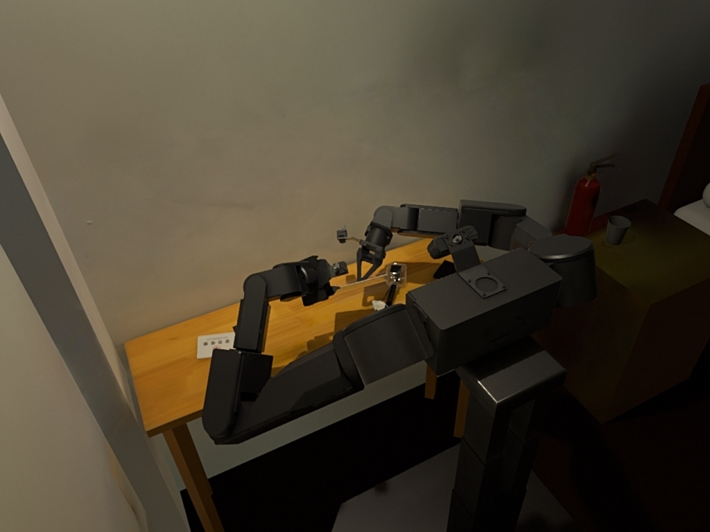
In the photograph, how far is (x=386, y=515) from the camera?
1.579m

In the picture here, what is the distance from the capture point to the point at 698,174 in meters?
2.192

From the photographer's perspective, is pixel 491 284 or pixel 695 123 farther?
pixel 695 123

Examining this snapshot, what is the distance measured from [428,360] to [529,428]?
0.262 metres

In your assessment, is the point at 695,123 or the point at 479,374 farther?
the point at 695,123

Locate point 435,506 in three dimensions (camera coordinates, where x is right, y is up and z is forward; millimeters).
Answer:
(228, -679, 1595)

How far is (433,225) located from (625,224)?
2.768ft

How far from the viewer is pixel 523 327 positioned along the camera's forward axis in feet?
3.387

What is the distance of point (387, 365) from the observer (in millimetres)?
909

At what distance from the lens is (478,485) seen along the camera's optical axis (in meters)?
1.134

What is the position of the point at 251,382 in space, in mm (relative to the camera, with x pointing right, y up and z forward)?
(-202, -226, 1099)

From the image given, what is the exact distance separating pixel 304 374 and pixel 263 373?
154 mm

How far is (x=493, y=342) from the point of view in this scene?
1.008 metres

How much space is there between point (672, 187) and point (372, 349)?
1793 mm

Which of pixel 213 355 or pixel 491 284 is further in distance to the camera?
pixel 213 355

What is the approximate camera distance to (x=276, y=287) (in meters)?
1.152

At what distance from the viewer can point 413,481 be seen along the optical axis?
165.4 cm
